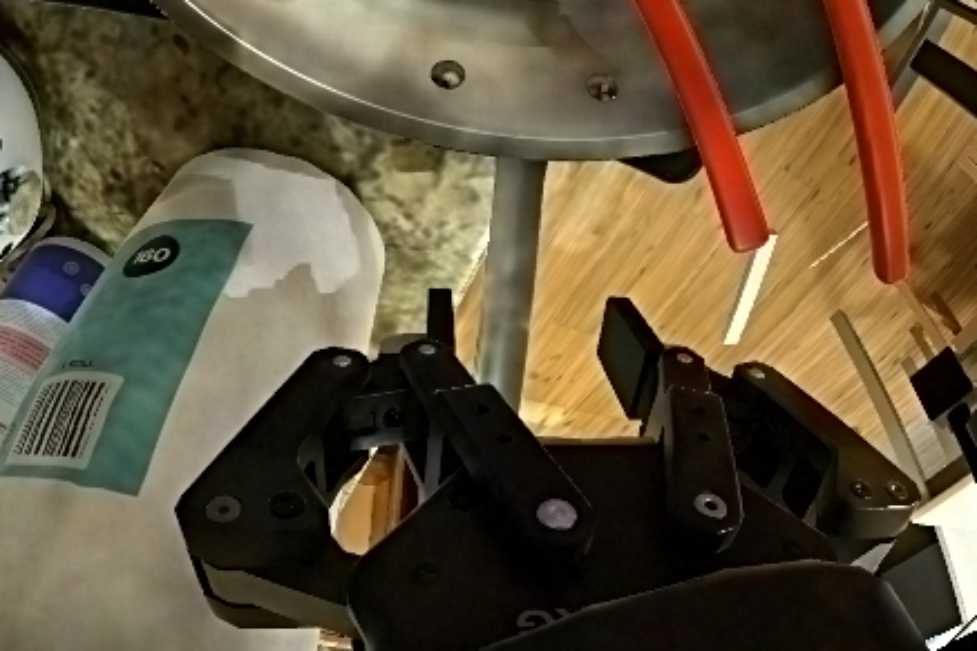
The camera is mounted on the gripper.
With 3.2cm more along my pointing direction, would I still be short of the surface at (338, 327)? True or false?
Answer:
True
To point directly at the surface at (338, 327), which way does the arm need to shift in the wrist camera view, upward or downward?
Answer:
down
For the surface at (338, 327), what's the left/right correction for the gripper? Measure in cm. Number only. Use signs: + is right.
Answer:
-7
